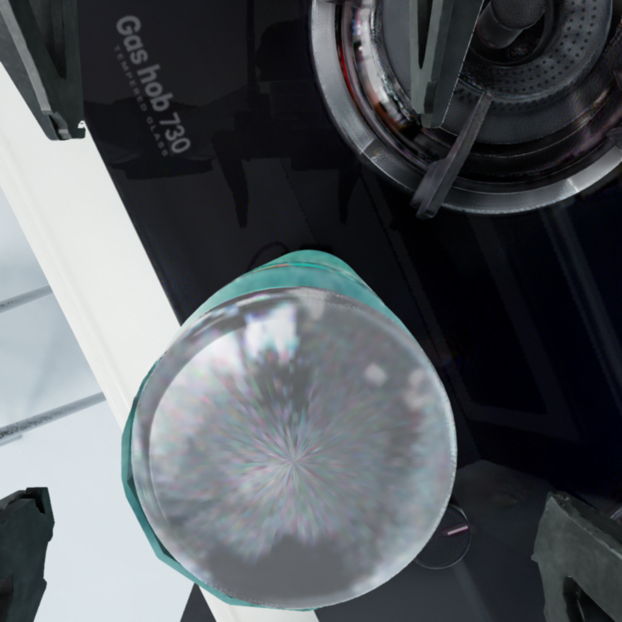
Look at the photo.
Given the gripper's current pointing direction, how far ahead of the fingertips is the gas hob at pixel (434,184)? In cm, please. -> Approx. 19 cm.
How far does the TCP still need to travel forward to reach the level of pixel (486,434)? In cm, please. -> Pixel (486,434) is 19 cm ahead.
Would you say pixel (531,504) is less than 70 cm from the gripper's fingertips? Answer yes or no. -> Yes
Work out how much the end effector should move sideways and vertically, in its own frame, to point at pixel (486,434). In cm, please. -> In the gripper's frame, pointing the fingers straight at pixel (486,434) calls for a shift of 11 cm to the right and 13 cm down.
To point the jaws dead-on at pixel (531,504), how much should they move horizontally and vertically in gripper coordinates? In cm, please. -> To center pixel (531,504) on the tool axis, the gripper moves 14 cm to the right and 17 cm down.
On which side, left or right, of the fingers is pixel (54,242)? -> Hmm, left.
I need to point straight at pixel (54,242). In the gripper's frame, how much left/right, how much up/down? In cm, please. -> In the tool frame, pointing the fingers straight at pixel (54,242) calls for a shift of 16 cm to the left and 2 cm down.
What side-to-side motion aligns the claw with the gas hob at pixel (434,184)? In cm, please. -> For the gas hob at pixel (434,184): 7 cm to the right.
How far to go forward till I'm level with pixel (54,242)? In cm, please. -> I'd say 24 cm.
